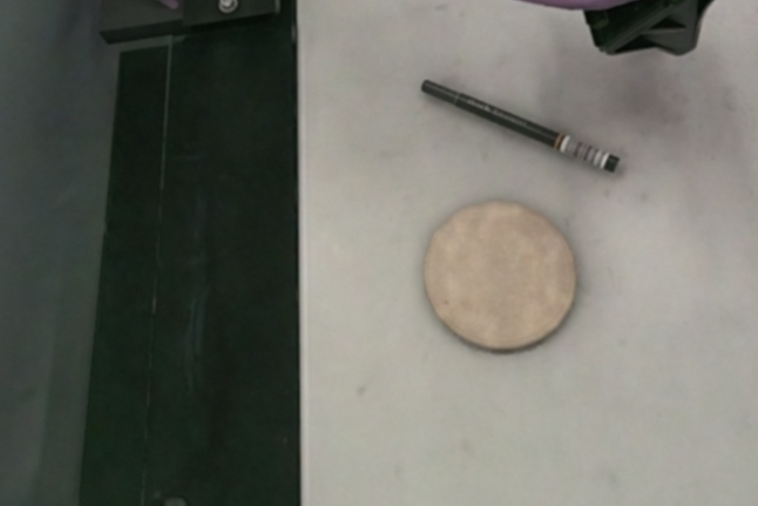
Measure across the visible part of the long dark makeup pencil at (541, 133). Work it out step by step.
Real size ≈ 14.3 cm
Edge pixels: (422, 84), (618, 166)
Size in pixels = √((618 − 422)² + (166 − 84)²) = 212 px
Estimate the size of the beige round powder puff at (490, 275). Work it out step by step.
Real size ≈ 9.2 cm
Edge pixels: (423, 275), (576, 275)
Size in pixels = 576 − 423 = 153 px
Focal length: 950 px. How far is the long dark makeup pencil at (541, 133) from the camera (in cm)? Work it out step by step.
Depth = focal length × real size / size in pixels = 950 × 14.3 / 212 = 64.1 cm
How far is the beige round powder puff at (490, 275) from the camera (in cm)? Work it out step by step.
Depth = focal length × real size / size in pixels = 950 × 9.2 / 153 = 57.1 cm
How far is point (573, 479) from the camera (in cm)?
53.0
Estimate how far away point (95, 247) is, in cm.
64.9
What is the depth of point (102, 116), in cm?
70.0
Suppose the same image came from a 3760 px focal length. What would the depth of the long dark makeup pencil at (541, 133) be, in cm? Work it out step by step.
Depth = focal length × real size / size in pixels = 3760 × 14.3 / 212 = 253.6 cm
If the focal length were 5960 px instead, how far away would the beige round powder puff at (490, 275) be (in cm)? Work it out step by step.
Depth = focal length × real size / size in pixels = 5960 × 9.2 / 153 = 358.4 cm
